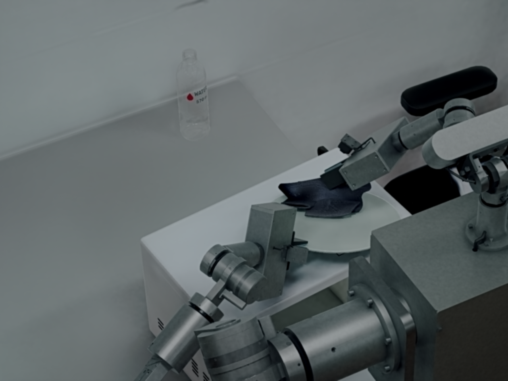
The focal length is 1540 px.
Does the clear water bottle located at (196, 75) fit in 0.03 m of space side to side? Return a boolean.
=> false
What depth does the camera see the clear water bottle located at (196, 75) at? (Unit: metres)
=> 3.2
